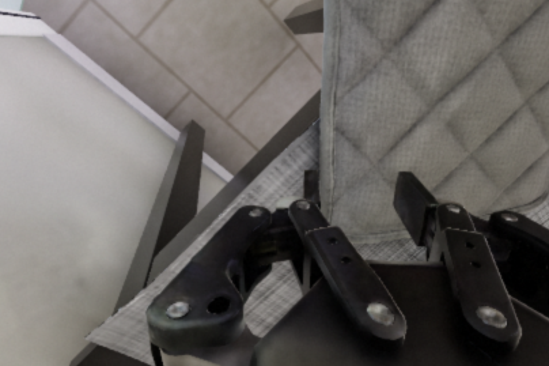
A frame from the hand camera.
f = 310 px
Pixel column 416, row 151: lateral and vertical shift needed to align the TCP?
5.2 cm right / 0.1 cm up
If the end effector travels 10 cm straight along where it's pointed, does it stop short of pixel column 500, row 158? Reply YES or NO.
NO
Sideways move to line up with pixel column 500, row 158, please.
12.4 cm right
Estimate how much forward motion is left before the fingertips draw level with pixel column 416, row 151.
approx. 5.4 cm
